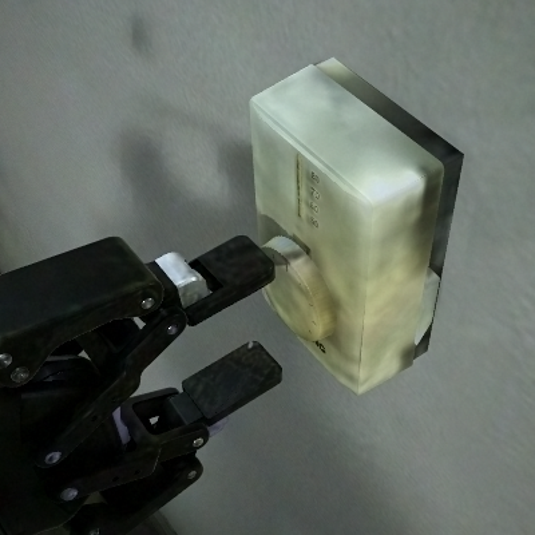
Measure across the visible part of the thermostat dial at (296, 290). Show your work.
Real span ≈ 4.3 cm
Endpoints: (271, 239), (321, 338)
Span in the image = √((321 - 271)² + (338 - 239)²) = 111 px
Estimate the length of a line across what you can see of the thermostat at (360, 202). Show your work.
Real span ≈ 12.7 cm
Endpoints: (352, 71), (373, 387)
Span in the image = √((373 - 352)² + (387 - 71)²) = 317 px
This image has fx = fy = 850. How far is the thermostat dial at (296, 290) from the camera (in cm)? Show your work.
Distance = focal length · real span / span in the image = 850 · 4.3 / 111 = 32.9 cm
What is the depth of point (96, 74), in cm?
57.2
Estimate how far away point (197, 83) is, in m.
0.436
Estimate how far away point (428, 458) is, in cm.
41.4
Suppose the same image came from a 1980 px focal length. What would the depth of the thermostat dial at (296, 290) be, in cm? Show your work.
Distance = focal length · real span / span in the image = 1980 · 4.3 / 111 = 76.7 cm
